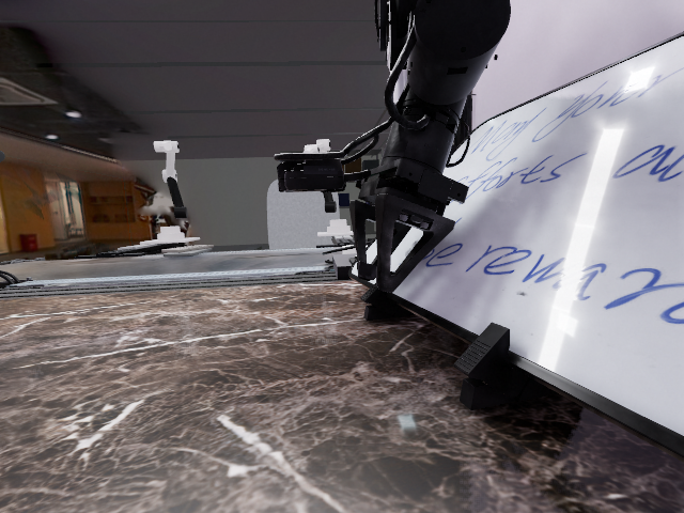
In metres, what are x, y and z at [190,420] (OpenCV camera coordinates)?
(-0.077, 0.083, 0.162)

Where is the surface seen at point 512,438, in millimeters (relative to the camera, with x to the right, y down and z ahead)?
(75, 81, 141)

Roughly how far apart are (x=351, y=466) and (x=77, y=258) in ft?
3.66

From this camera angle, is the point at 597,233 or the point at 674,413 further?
the point at 597,233

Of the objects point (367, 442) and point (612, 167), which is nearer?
point (367, 442)

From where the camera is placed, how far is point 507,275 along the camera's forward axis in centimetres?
20.3

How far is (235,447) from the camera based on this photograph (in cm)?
14.2

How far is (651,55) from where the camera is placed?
0.26 metres

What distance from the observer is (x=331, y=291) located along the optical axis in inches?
16.87

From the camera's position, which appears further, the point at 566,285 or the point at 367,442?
the point at 566,285

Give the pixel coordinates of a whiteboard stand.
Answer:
(484, 392)

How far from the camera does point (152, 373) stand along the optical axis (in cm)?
21.4

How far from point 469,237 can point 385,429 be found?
173 mm

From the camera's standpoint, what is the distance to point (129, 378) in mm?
208

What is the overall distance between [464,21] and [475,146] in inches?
9.30

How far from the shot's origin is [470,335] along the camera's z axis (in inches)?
7.39

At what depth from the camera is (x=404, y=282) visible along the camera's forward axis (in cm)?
29.4

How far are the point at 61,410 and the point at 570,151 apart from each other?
1.236ft
